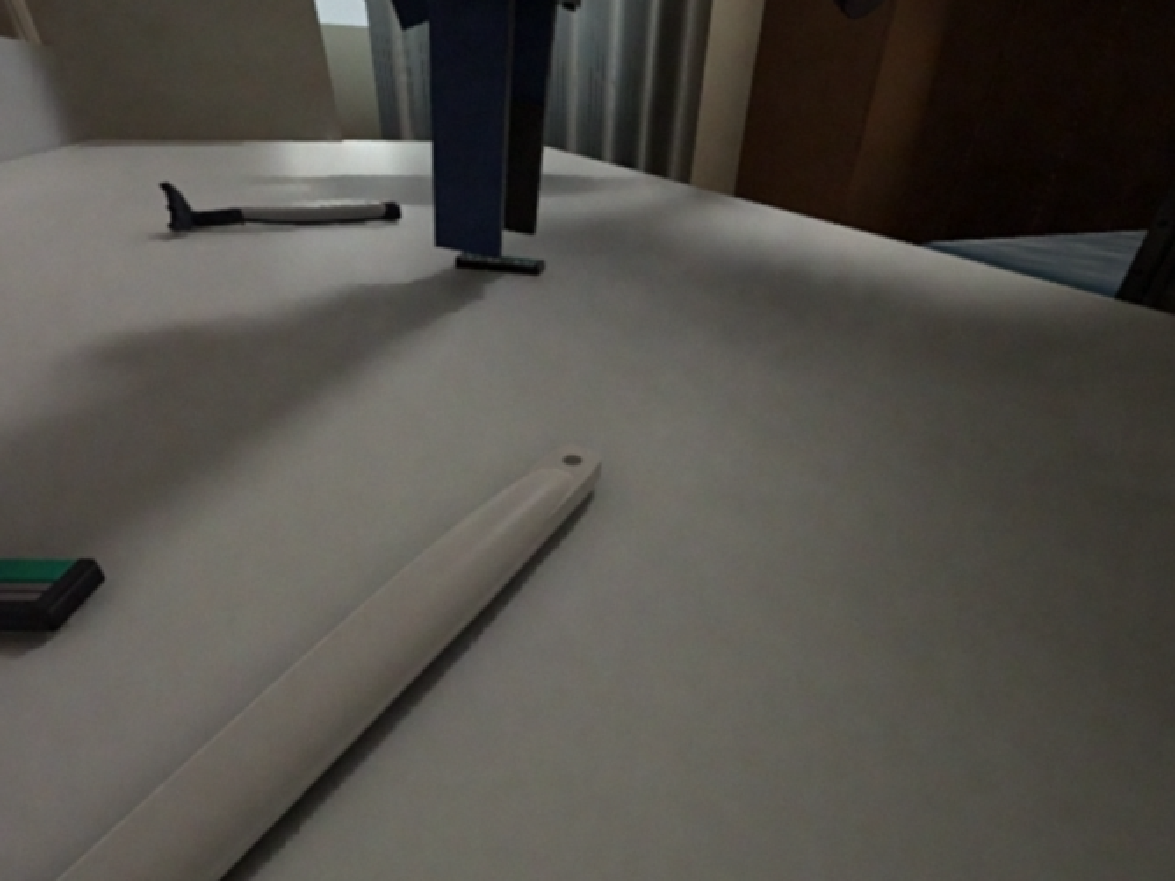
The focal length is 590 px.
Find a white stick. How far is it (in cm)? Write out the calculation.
Position in the image: (215, 827)
Opposite edges: (177, 770), (248, 849)
Apparent span = √((248 - 177)² + (849 - 770)²) = 106 px
True span ≈ 1.0 cm
Depth = focal length · true span / apparent span = 590 · 1.0 / 106 = 5.6 cm
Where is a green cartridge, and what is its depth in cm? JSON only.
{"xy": [13, 608], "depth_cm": 8.0}
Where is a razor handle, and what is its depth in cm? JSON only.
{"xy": [325, 214], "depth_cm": 31.8}
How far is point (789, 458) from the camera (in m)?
0.129
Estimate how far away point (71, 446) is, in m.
0.122
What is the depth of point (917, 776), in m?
0.069
